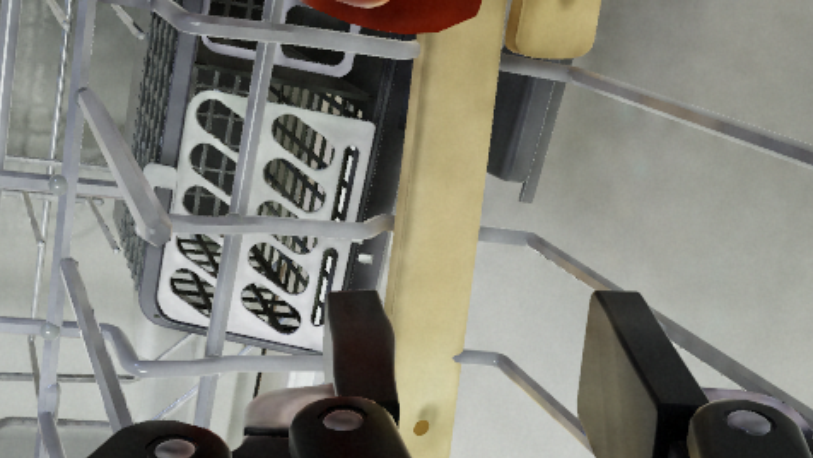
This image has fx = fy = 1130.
**Question:** Measured only along the gripper's pointing direction, how far away from the fingertips is the spot at (665, 327) (mm)?
**Answer:** 48 millimeters

**Question:** how far in front of the tool tip is the spot at (573, 289), along the approach
Report lengths in mm.
**Answer:** 301 millimeters

**Question:** Gripper aimed at the spot at (665, 327), within 30 millimeters?
**Answer:** no

**Question:** L/R offset to the spot at (573, 289) from the tips (mm)?
**Answer:** 94 millimeters right

